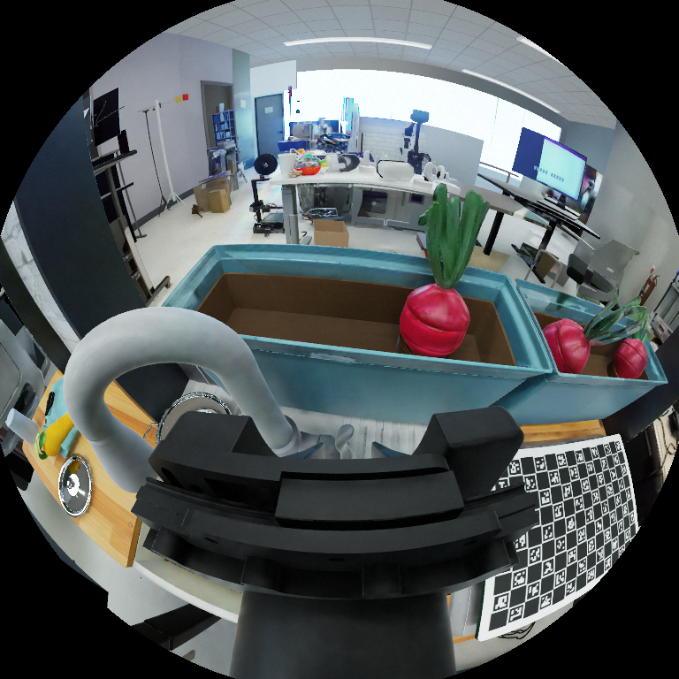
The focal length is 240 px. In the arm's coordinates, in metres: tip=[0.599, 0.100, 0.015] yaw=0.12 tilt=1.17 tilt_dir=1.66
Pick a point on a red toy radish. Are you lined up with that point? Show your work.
Red toy radish: pixel (440, 329)
Going straight down, the gripper lands at: (345, 458)
Gap right in the picture ≈ 0.056 m
Gap up in the picture ≈ 0.055 m
Picture right, in the arm's axes = (cos(yaw), sin(yaw)) = (cos(0.12), sin(0.12)) = (0.993, 0.120)
Picture up, in the arm's axes = (-sin(yaw), cos(yaw)) = (-0.120, 0.993)
Move = gap right · picture right + gap up · picture up = 0.056 · (0.993, 0.120) + 0.055 · (-0.120, 0.993) = (0.049, 0.061) m
Target = tip + move = (0.599, 0.100) + (0.049, 0.061) = (0.648, 0.161) m
Distance to move = √(0.049² + 0.061²) = 0.078 m
Lined up (within 0.02 m)? 0.078 ≥ 0.02, so no
